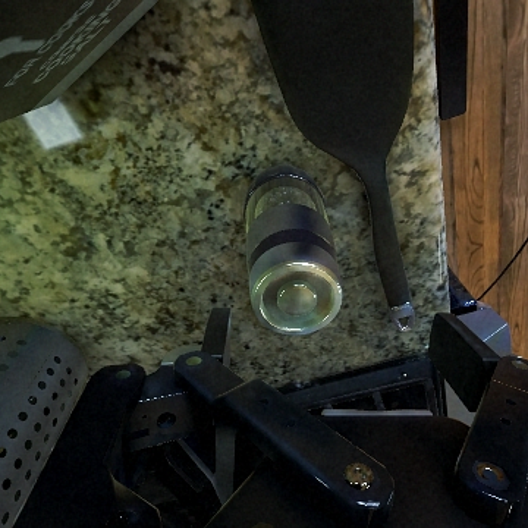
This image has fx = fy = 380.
how much up/down does the arm need to go, in the end effector's frame, to face the stove grate at (326, 404) straight on
Down 21.9 centimeters.
how much to move the arm left or right and up or down so it lines up with the pepper mill
Left 2.2 centimeters; up 4.1 centimeters.
left or right of the gripper, the point at (28, 128)?
Left.
Still short of the pepper mill after the jaws advance 10 centimeters straight ahead? (Y/N)
N.
Which is closest to the pincers, the point at (251, 313) or the black spatula at (348, 106)?
The black spatula at (348, 106).
How far ahead along the tool axis is the stove grate at (326, 404) from the TCP?
Roughly 21.4 centimeters.
